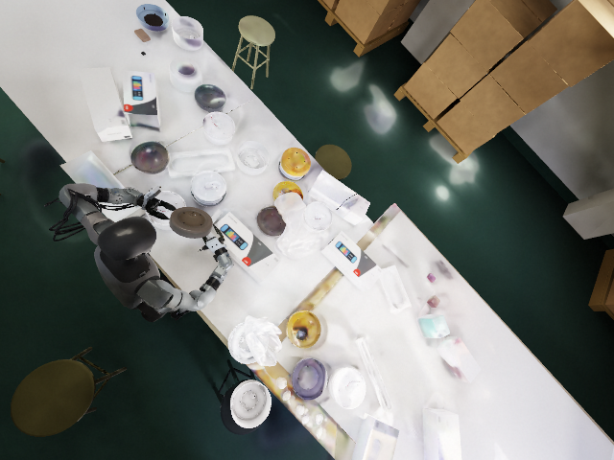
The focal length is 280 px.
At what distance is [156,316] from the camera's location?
123.1 cm

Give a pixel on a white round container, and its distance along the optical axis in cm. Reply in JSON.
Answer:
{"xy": [181, 34], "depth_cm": 168.4}

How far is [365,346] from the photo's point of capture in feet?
4.733

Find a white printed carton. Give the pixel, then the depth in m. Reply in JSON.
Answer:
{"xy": [247, 245], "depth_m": 1.324}

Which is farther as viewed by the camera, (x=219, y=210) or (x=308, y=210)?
(x=308, y=210)

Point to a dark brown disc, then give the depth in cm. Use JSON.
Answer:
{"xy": [180, 220], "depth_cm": 113.0}

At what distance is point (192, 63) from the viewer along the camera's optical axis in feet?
5.087

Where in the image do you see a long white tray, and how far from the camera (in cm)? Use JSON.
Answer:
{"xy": [213, 162], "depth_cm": 149.6}

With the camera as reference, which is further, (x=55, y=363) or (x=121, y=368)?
(x=121, y=368)

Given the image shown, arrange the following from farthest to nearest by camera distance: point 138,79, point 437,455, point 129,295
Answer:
point 138,79 > point 437,455 > point 129,295

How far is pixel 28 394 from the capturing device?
1178mm

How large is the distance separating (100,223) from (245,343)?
0.771 metres

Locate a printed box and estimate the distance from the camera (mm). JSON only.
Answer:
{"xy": [147, 108], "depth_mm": 1369}

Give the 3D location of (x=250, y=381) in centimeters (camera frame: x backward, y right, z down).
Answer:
(-123.9, -25.3, 68.4)

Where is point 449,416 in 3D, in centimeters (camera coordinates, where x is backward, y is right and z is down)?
(-138.6, 70.5, 92.7)

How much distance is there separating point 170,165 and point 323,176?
81.4 centimetres

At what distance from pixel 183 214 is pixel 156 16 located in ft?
4.516

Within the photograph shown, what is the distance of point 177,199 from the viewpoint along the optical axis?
1.308 metres

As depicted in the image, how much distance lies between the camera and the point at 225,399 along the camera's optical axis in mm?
1246

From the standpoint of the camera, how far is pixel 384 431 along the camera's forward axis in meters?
1.261

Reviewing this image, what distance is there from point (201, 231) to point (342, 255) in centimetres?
71.9

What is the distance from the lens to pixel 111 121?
129.3 centimetres
